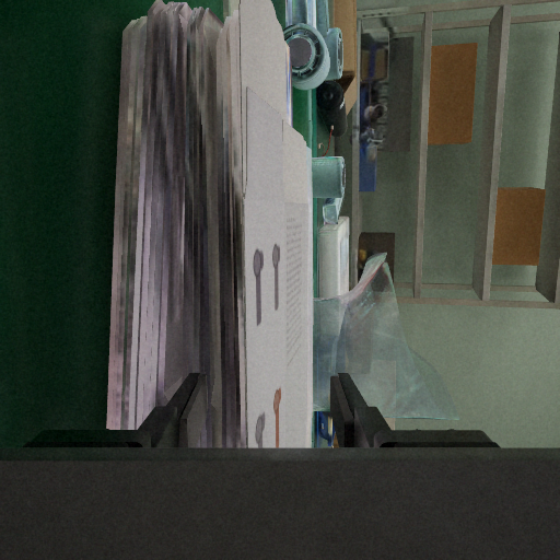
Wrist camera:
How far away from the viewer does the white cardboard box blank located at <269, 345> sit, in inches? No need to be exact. 9 in
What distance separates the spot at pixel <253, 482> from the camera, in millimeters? 89 mm
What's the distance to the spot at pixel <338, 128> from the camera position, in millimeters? 907 mm
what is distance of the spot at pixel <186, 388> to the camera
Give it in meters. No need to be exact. 0.17 m
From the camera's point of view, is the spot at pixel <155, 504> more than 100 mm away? no
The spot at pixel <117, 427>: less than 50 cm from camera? yes
